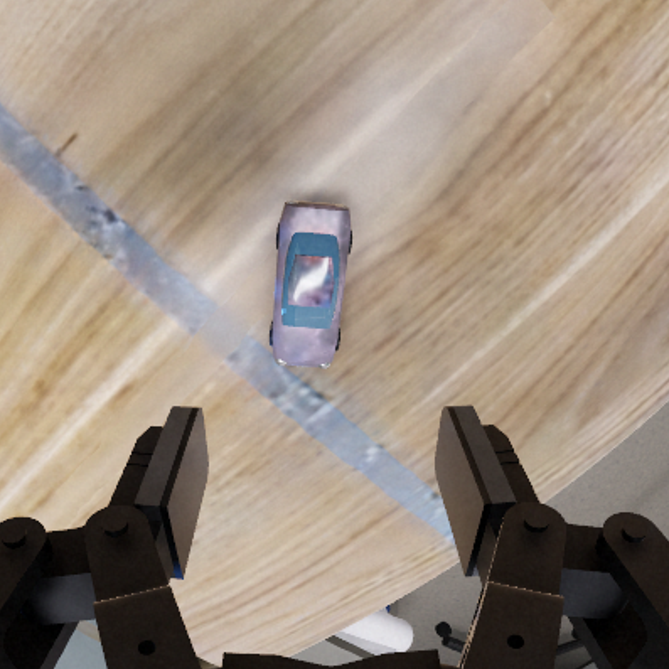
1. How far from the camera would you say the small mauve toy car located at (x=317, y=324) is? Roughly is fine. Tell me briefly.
The small mauve toy car located at (x=317, y=324) sits 22 centimeters from the camera.
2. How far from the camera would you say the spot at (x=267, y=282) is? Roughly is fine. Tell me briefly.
The spot at (x=267, y=282) sits 23 centimeters from the camera.
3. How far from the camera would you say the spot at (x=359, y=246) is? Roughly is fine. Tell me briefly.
The spot at (x=359, y=246) sits 23 centimeters from the camera.
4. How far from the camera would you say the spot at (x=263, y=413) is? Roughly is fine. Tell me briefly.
The spot at (x=263, y=413) sits 26 centimeters from the camera.
